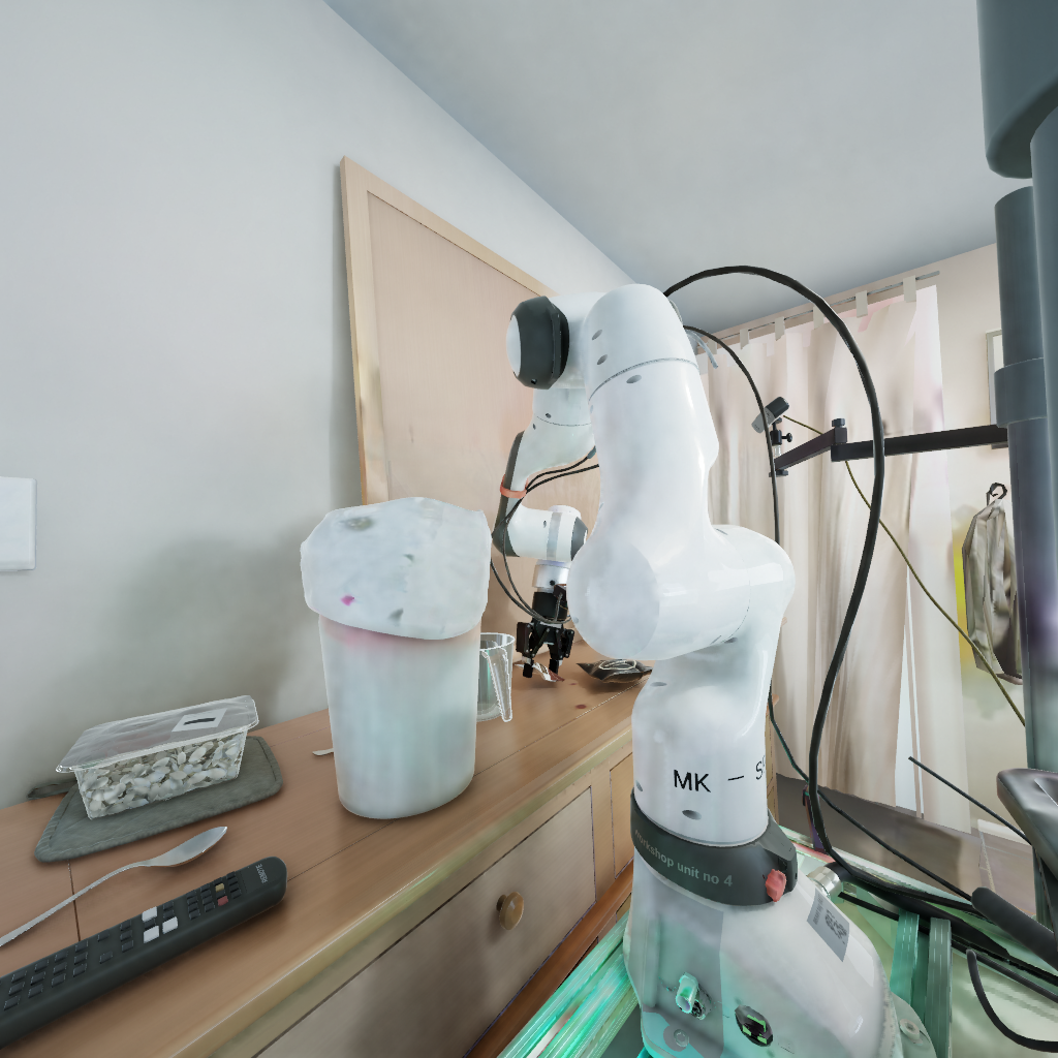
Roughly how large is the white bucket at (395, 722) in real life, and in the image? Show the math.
True span ≈ 19.5 cm
Edge pixels: (393, 818), (399, 635)
Span in the image = sqrt((399 - 393)^2 + (818 - 635)^2) = 183 px
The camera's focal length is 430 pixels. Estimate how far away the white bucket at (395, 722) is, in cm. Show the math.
Depth = focal length * true span / span in the image = 430 * 19.5 / 183 = 45.8 cm
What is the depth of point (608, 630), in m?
0.307
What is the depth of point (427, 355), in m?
0.961
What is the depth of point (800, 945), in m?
0.305
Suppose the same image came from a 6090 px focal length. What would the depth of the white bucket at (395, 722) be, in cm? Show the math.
Depth = focal length * true span / span in the image = 6090 * 19.5 / 183 = 648.9 cm
